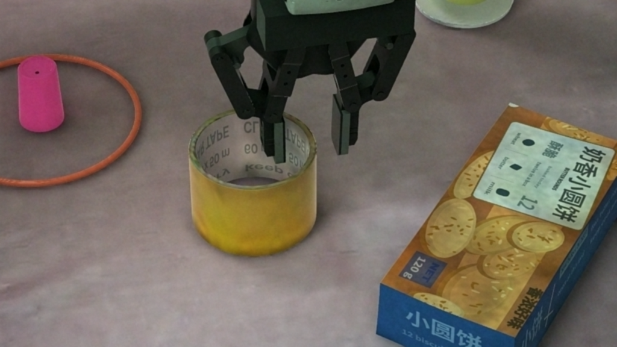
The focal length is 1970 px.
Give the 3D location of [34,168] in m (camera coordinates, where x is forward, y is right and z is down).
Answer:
(1.381, -0.192, -0.004)

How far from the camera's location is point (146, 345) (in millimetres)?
1252

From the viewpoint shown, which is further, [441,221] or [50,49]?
[50,49]

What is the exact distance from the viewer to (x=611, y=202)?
1.31 metres

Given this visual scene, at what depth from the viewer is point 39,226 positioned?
1336 millimetres

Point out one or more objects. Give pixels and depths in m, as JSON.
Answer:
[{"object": "pink cup", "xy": [49, 114], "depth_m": 1.402}, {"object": "orange ring", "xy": [125, 84], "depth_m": 1.443}]

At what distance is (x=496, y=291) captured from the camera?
1220mm

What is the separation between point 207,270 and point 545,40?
34.9cm

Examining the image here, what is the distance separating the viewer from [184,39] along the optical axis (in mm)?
1491

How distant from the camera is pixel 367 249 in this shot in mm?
1318

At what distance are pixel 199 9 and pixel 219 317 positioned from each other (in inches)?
13.08

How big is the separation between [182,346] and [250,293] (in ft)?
0.21

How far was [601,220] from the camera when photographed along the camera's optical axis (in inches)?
51.24

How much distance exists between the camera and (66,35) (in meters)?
1.50

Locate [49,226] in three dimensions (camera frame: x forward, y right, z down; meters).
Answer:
(1.336, -0.176, 0.036)

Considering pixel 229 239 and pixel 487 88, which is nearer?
pixel 229 239

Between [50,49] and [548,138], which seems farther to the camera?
[50,49]

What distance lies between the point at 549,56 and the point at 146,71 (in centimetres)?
30.0
